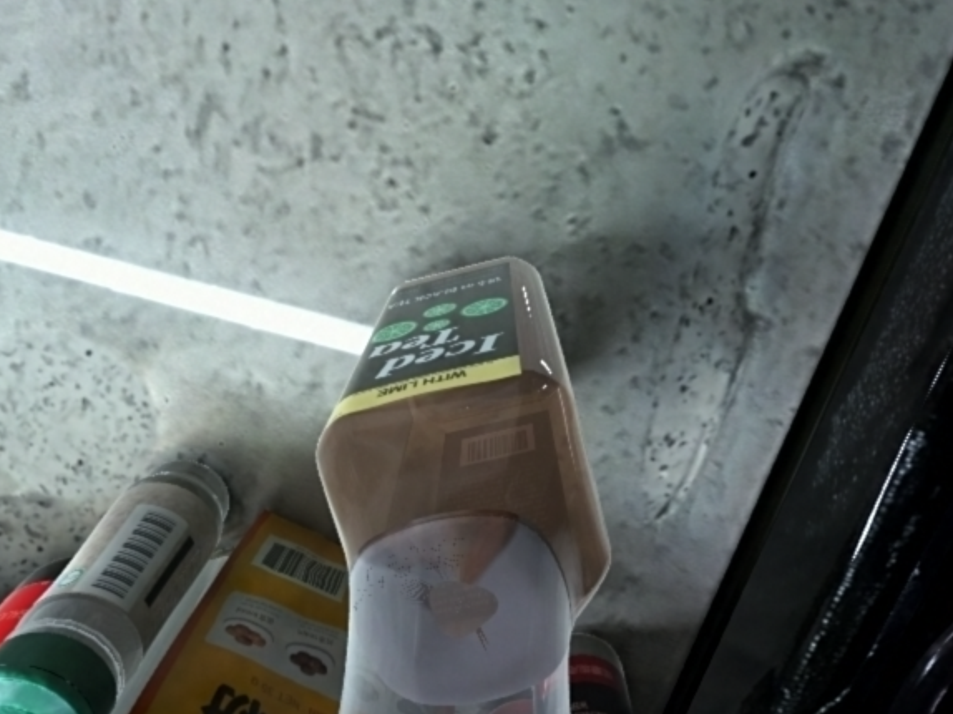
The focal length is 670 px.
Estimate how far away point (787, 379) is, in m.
0.282
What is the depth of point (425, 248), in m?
0.268
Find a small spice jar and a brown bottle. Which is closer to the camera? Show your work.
Small spice jar: pixel (143, 525), depth ≈ 24.5 cm
Brown bottle: pixel (455, 533), depth ≈ 12.0 cm
Depths: 12.0 < 24.5
Answer: brown bottle
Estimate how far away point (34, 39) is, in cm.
24.7
